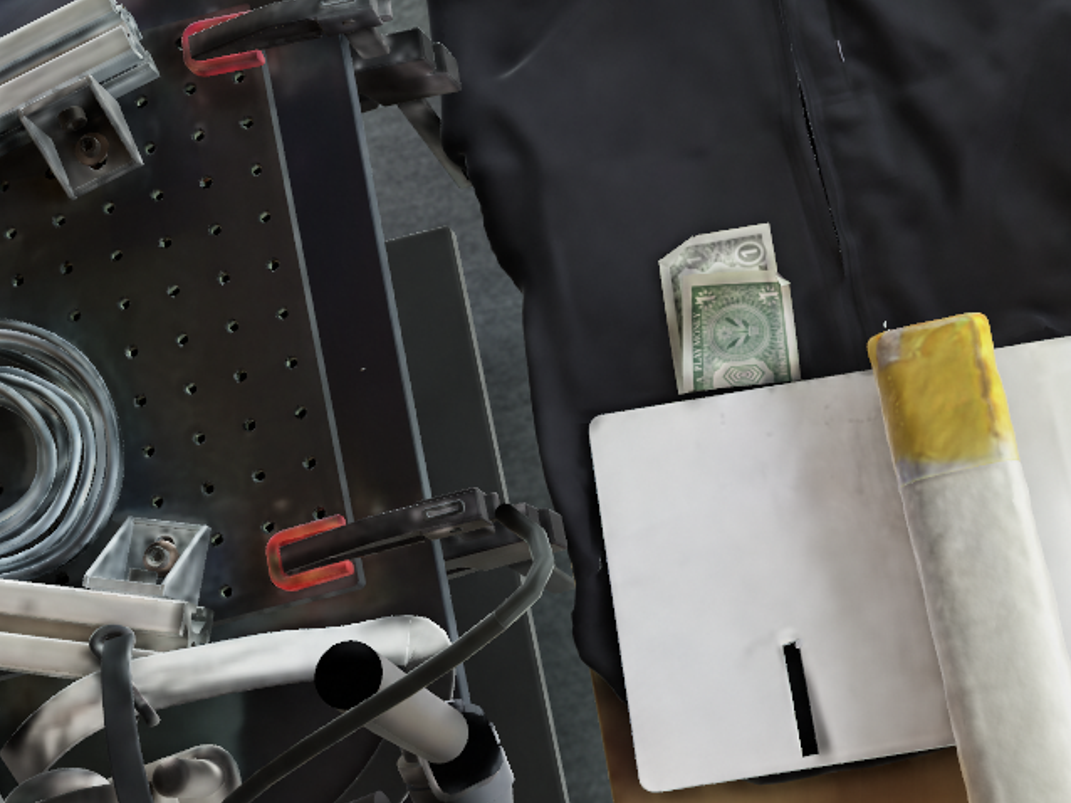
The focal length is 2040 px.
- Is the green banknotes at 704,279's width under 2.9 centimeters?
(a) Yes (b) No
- b
